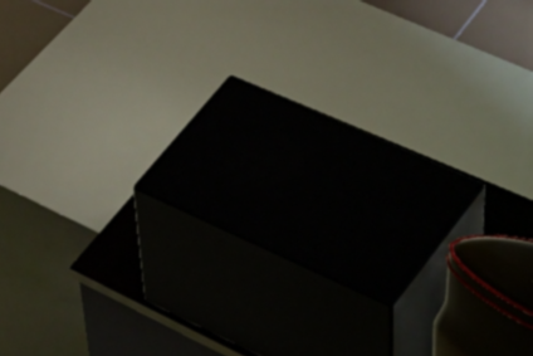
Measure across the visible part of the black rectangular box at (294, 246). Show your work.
Actual size ~ 40.1 cm
Edges: (249, 350), (348, 125)
Apparent size = sqrt((348 - 249)**2 + (350 - 125)**2) = 246 px
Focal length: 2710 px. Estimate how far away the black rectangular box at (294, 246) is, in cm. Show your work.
Distance = focal length * actual size / apparent size = 2710 * 40.1 / 246 = 441.8 cm
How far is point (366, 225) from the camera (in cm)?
422.0
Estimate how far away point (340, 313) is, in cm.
420.9
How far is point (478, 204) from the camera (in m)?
4.267
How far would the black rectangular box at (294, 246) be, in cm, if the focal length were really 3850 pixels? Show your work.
Distance = focal length * actual size / apparent size = 3850 * 40.1 / 246 = 627.6 cm
